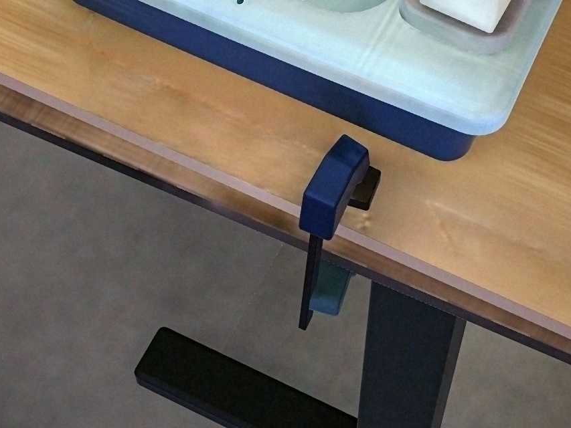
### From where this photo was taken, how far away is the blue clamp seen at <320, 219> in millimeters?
About 691 mm

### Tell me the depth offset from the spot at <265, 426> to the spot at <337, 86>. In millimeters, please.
About -629 mm

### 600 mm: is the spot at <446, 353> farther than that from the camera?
Yep

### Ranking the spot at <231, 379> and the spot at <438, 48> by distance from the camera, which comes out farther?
The spot at <231, 379>

